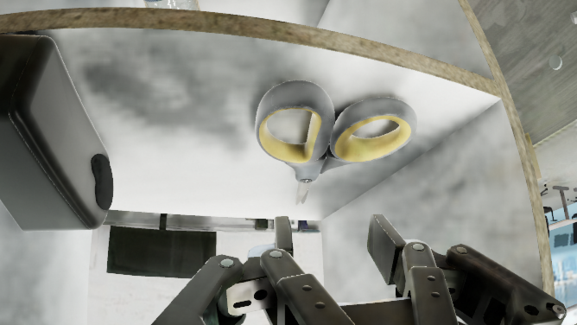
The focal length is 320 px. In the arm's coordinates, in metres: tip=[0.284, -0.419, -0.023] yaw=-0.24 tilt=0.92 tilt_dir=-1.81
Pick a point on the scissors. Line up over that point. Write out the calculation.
Scissors: at (306, 163)
Spot straight below the gripper: (323, 151)
Gap right in the image ≈ -0.009 m
Gap up in the image ≈ -0.020 m
Image right, in the arm's axes = (cos(yaw), sin(yaw)) = (cos(-0.24), sin(-0.24)) = (0.971, -0.238)
Image up, in the arm's axes = (-sin(yaw), cos(yaw)) = (0.238, 0.971)
Move = gap right × image right + gap up × image up = -0.009 × (0.971, -0.238) + (-0.020) × (0.238, 0.971) = (-0.013, -0.017) m
Target = tip + move = (0.284, -0.419) + (-0.013, -0.017) = (0.271, -0.436) m
Length of the move = √((-0.013)² + (-0.017)²) = 0.021 m
Lined up to begin with (within 0.02 m)? 0.021 ≥ 0.02, so no
